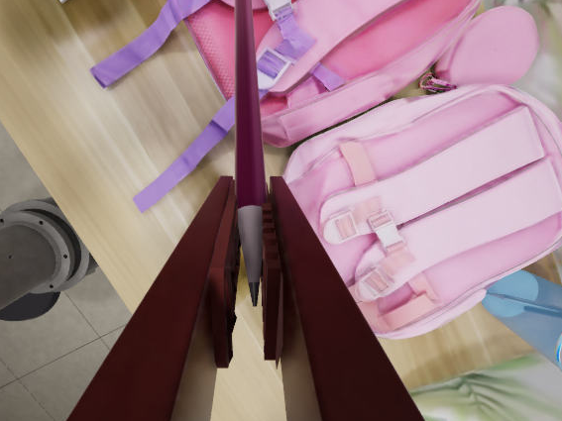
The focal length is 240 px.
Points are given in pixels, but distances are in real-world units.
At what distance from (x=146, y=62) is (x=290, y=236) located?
353 mm

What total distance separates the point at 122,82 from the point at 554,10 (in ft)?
1.568

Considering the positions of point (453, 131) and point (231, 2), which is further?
point (453, 131)

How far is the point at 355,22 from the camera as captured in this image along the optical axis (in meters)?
0.249

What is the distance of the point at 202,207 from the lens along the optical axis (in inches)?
1.96

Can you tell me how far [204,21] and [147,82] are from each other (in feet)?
0.349

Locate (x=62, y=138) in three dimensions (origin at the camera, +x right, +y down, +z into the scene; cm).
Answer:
(-30.3, -10.1, 29.1)

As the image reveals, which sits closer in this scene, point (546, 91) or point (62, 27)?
point (62, 27)

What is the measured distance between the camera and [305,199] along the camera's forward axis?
0.308 meters

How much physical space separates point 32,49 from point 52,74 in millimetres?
37

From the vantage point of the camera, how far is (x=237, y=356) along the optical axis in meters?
0.399

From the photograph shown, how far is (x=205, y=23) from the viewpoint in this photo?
0.246 m

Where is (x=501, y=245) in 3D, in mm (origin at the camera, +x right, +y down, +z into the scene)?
(260, 40, 338)

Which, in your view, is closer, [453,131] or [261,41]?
[261,41]

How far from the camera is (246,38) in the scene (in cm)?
8.8

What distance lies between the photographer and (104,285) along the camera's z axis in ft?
3.686

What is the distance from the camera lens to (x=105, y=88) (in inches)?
11.09
